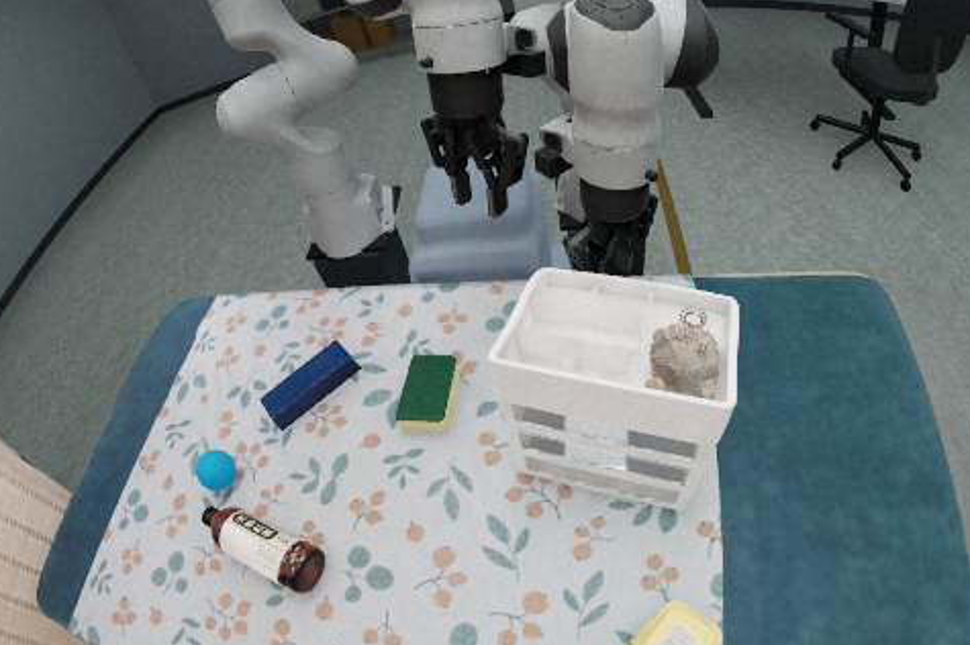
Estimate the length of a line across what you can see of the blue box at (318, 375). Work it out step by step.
Actual span ≈ 15.1 cm
Edge pixels: (269, 414), (347, 353)
Apparent span = √((347 - 269)² + (414 - 353)²) = 99 px
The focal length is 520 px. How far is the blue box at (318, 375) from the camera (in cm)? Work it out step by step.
Distance from the camera = focal length · actual span / apparent span = 520 · 15.1 / 99 = 79.3 cm
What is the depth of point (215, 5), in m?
0.669
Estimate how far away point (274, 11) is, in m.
0.695
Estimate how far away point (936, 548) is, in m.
0.394
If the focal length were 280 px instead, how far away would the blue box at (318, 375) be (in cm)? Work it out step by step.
Distance from the camera = focal length · actual span / apparent span = 280 · 15.1 / 99 = 42.7 cm
